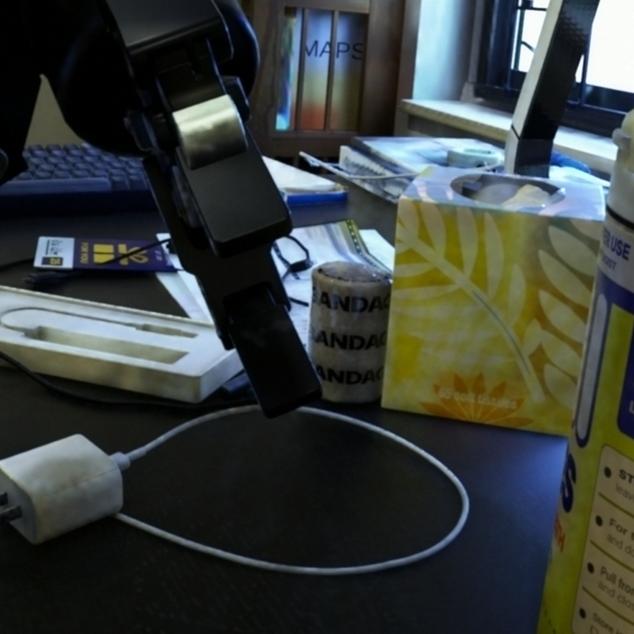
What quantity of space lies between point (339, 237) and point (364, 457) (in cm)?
39.9

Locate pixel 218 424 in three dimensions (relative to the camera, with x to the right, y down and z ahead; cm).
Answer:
(-5.5, 6.0, 56.4)

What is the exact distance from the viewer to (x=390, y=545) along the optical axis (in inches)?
17.87

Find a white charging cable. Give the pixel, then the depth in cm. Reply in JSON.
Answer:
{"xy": [245, 561], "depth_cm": 43.0}

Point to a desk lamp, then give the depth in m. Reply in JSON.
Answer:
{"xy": [526, 130], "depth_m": 0.901}

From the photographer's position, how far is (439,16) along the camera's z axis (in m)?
1.801

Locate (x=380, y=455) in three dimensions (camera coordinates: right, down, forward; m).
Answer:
(0.034, 0.075, 0.540)

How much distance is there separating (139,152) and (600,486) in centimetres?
20.4

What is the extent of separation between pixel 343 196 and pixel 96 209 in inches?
11.29

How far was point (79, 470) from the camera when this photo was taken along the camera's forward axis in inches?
17.39

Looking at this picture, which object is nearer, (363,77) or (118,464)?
(118,464)

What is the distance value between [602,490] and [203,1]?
17.7cm

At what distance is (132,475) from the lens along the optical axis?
1.644 ft

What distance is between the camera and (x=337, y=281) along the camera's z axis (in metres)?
0.573

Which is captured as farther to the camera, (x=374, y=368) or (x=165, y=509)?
(x=374, y=368)

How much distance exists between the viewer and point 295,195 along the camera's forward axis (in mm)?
1111

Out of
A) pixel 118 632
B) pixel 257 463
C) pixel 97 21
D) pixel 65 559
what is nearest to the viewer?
pixel 97 21

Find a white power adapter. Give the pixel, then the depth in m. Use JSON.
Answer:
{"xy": [76, 476], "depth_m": 0.438}

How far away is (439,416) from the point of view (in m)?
0.590

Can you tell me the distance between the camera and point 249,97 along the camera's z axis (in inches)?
69.82
